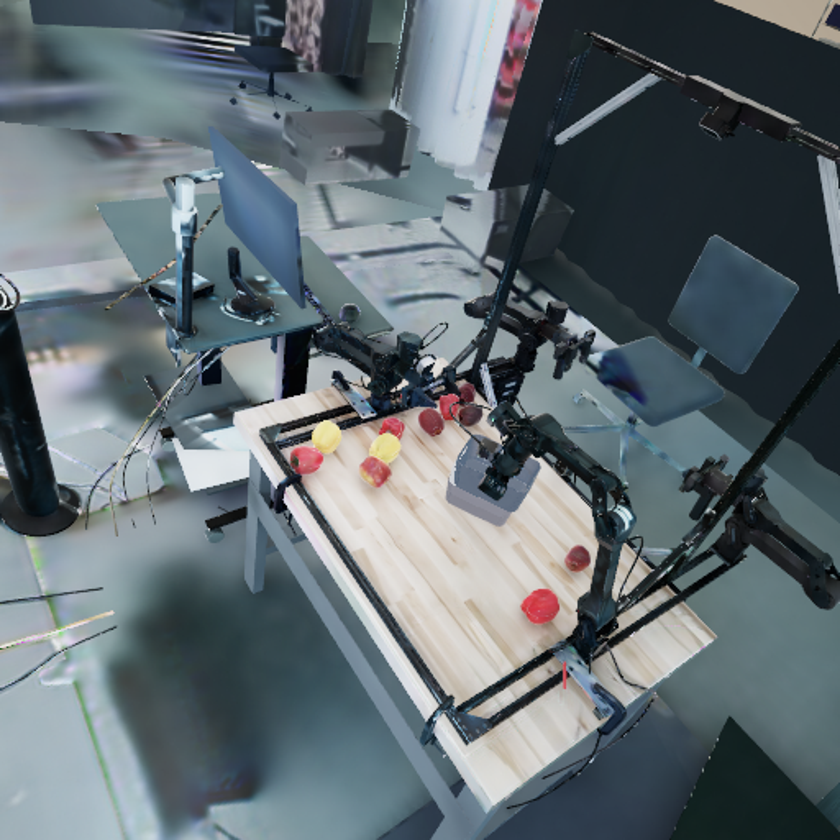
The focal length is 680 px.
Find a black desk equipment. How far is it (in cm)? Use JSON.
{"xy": [241, 305], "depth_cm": 207.2}
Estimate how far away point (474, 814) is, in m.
1.510
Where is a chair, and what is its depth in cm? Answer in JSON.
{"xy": [637, 373], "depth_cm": 319.3}
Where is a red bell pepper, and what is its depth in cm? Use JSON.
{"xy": [530, 606], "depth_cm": 160.5}
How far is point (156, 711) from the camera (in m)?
2.120
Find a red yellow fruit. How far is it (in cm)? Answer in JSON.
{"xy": [369, 471], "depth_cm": 181.9}
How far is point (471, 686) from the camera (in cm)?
148.7
